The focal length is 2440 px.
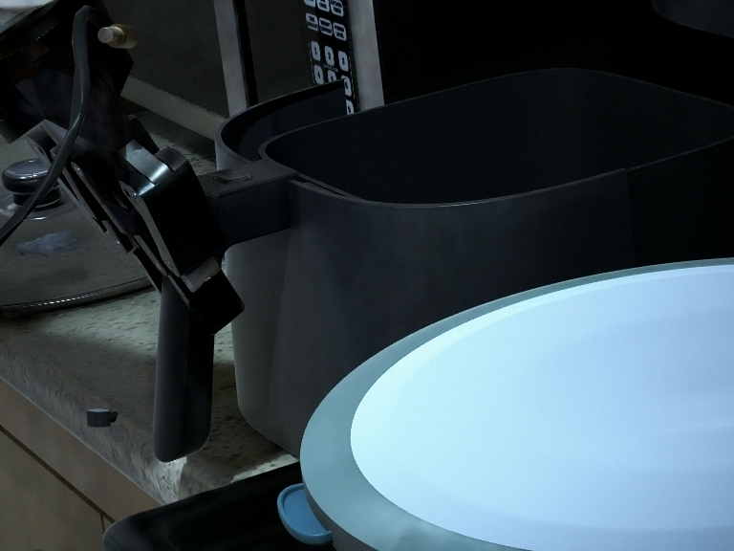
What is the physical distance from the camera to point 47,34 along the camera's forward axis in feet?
3.427

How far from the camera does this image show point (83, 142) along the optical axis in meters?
1.061

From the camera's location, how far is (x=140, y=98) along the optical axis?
69.81 inches

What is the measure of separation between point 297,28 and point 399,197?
0.221 m

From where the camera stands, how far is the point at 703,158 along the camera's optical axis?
1133 millimetres

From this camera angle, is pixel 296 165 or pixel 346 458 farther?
pixel 296 165

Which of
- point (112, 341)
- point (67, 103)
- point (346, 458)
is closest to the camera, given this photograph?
point (346, 458)

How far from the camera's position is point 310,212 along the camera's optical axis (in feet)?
3.643

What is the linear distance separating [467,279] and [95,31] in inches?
7.63

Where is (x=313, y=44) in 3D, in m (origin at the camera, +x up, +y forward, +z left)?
(0.138, 1.459, 0.032)

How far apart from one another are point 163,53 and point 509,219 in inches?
26.73

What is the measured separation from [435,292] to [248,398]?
0.185 meters

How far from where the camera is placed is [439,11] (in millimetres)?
1407

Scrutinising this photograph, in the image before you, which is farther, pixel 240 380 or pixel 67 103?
pixel 240 380

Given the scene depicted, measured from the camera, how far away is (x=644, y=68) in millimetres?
1479

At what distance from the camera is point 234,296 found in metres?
1.116

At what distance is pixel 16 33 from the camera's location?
102.6 centimetres

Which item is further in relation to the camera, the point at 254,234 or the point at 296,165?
the point at 296,165

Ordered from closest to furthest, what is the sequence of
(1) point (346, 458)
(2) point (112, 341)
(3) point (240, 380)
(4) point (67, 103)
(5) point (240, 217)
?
(1) point (346, 458), (4) point (67, 103), (5) point (240, 217), (3) point (240, 380), (2) point (112, 341)

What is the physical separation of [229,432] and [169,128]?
62.3 centimetres

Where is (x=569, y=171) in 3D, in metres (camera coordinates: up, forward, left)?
(0.056, 1.320, -0.109)

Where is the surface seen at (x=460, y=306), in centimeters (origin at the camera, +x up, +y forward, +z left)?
(-1.4, 107.0, -4.1)

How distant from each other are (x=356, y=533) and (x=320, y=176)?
0.482 metres
